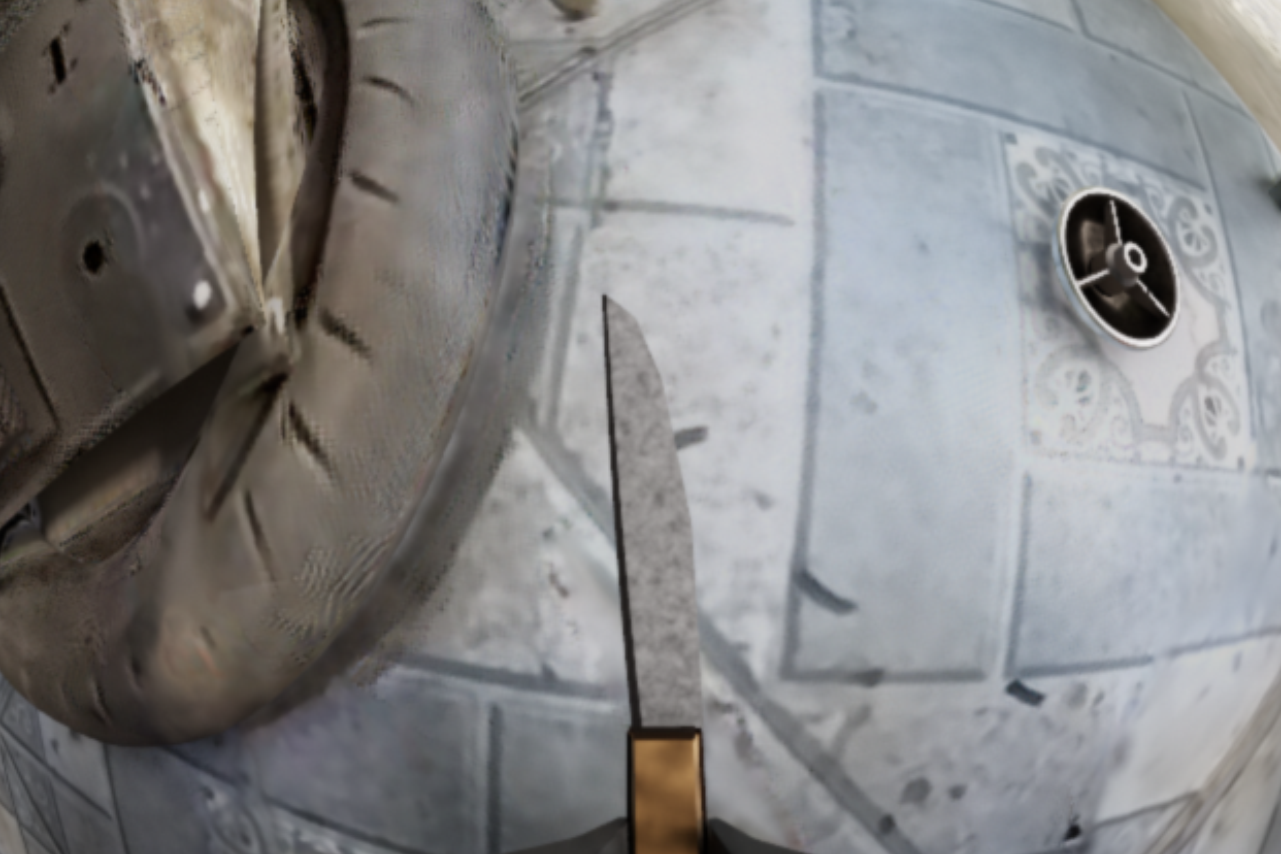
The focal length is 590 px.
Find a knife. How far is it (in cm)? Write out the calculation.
Pixel: (644, 568)
Endpoints: (621, 606), (696, 603)
Size in pixels = sqrt((696 - 621)^2 + (606 - 603)^2) = 75 px
True size: about 1.7 cm
Depth = focal length * true size / size in pixels = 590 * 1.7 / 75 = 13.4 cm
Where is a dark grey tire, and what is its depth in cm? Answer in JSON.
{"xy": [378, 326], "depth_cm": 14.3}
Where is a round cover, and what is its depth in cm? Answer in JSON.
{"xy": [1100, 285], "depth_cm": 20.8}
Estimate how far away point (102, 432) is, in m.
0.120
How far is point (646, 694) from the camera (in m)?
0.124
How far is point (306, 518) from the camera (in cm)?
13.7
